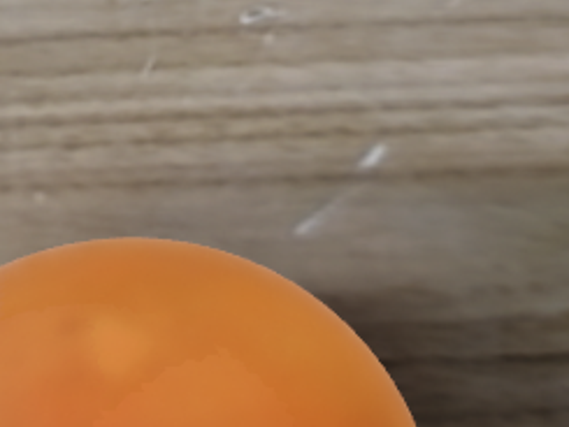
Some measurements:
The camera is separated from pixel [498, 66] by 0.203 meters.
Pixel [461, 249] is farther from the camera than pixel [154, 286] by 0.072 meters.
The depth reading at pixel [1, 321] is 0.113 meters.
